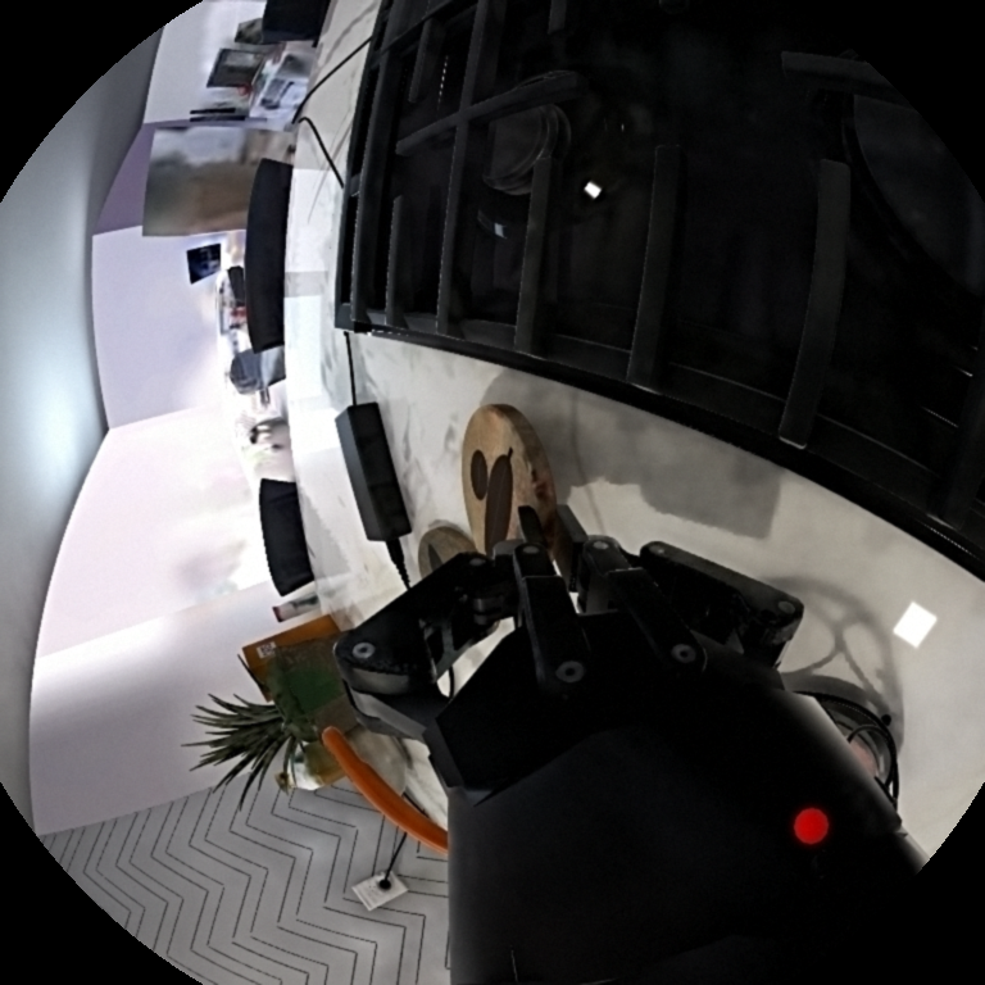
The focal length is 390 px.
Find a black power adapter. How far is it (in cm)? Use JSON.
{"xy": [367, 455], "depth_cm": 33.3}
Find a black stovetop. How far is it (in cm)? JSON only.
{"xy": [543, 296], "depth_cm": 15.2}
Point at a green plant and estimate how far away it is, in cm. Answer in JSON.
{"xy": [313, 697], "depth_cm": 49.3}
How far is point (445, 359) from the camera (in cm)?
25.7
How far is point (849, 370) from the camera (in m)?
0.10
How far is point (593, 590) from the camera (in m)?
0.12
